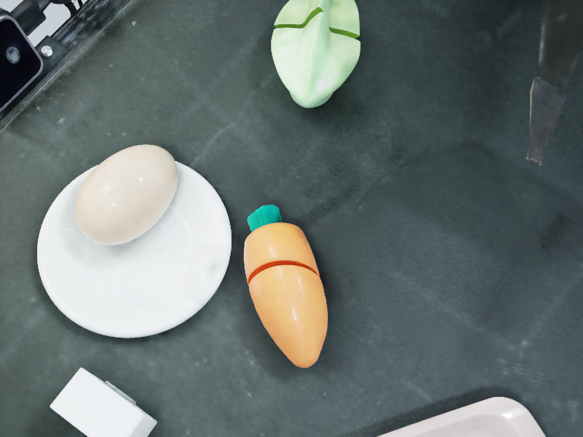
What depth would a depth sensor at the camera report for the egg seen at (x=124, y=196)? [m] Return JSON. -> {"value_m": 0.331}
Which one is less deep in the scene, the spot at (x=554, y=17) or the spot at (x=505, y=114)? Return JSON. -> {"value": "spot at (x=554, y=17)"}
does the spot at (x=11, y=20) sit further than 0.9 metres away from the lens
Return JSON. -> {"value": false}
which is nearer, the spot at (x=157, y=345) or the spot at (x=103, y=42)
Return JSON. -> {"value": "spot at (x=157, y=345)"}
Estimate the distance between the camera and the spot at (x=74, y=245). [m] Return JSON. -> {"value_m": 0.359}
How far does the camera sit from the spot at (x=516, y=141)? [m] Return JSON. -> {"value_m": 0.394}
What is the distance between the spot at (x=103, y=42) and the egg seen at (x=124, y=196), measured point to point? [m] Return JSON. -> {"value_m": 0.130}
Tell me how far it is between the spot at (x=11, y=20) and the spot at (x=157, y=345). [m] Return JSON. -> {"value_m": 0.189}
